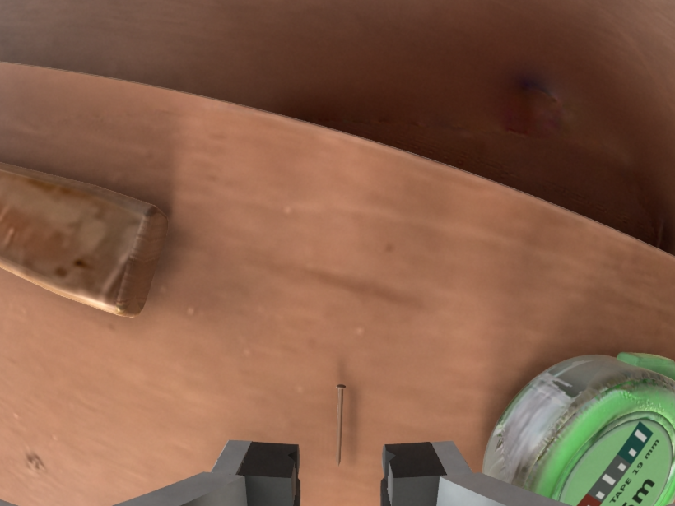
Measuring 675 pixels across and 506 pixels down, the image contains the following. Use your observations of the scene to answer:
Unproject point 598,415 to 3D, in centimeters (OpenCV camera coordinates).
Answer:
(6.1, 3.8, 8.3)

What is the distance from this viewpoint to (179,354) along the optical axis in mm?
113

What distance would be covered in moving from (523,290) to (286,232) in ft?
0.22

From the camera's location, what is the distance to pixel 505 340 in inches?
4.50

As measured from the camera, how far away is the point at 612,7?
15.7 centimetres

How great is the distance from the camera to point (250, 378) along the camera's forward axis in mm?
113

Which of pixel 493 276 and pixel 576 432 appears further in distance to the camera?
pixel 493 276

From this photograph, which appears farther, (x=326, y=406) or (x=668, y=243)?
(x=668, y=243)

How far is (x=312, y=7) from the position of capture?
15.5 centimetres

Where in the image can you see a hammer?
(50, 240)

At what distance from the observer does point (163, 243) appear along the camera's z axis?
0.355ft

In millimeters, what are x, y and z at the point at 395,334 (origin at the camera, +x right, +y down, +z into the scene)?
(16, 22, 114)

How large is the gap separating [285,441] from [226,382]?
0.077 feet

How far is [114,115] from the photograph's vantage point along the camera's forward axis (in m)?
0.11

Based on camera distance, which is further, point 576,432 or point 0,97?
point 0,97

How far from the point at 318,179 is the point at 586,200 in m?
0.12

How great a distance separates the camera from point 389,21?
0.15m

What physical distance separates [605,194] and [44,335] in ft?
0.71
